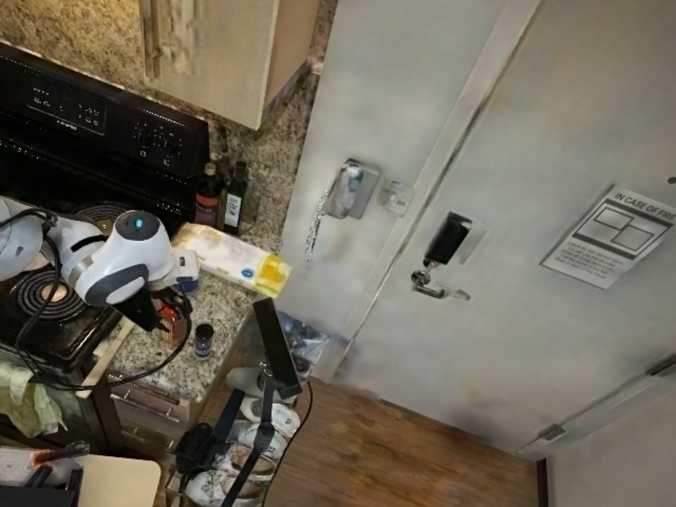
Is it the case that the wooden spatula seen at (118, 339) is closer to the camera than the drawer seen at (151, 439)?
Yes.

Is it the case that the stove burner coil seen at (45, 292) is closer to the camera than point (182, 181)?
Yes.

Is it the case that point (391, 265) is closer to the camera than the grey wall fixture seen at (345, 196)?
No.

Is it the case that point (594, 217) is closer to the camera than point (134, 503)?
No.

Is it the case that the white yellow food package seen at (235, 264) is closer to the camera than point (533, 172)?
No.

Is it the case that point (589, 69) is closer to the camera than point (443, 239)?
Yes.

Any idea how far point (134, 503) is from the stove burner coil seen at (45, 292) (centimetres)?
53.9 cm.

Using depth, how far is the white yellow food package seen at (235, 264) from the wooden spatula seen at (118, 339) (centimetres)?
36.0 cm.

